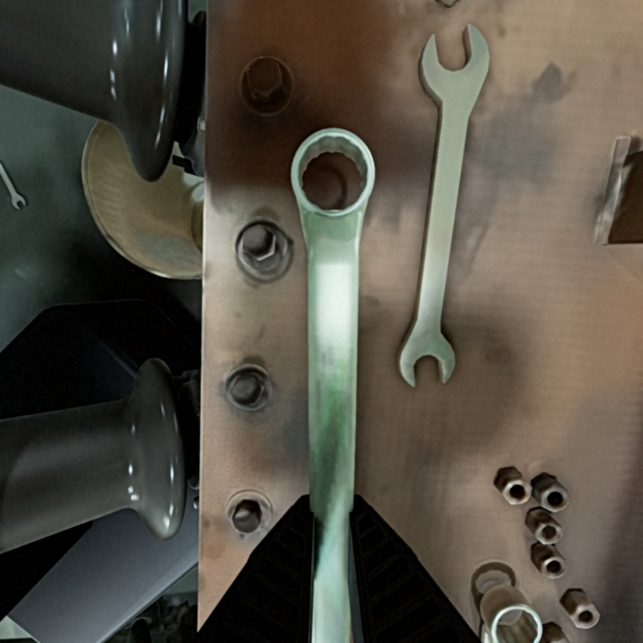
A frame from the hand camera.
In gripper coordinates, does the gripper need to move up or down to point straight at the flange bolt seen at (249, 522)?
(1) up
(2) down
(2)
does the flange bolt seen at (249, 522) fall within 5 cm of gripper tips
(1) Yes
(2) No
(2)
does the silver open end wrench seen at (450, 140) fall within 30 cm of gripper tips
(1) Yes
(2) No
(1)
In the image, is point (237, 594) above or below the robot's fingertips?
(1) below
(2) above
(1)
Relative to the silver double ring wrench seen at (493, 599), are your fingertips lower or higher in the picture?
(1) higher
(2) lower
(1)
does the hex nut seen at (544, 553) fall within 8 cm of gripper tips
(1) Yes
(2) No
(2)
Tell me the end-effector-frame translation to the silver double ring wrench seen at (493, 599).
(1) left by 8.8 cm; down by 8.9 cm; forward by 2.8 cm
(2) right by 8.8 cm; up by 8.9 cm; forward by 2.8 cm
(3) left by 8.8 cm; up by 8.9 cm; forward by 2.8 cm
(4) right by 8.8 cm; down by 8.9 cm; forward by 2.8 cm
(4)
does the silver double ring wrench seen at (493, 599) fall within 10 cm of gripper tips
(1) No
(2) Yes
(1)
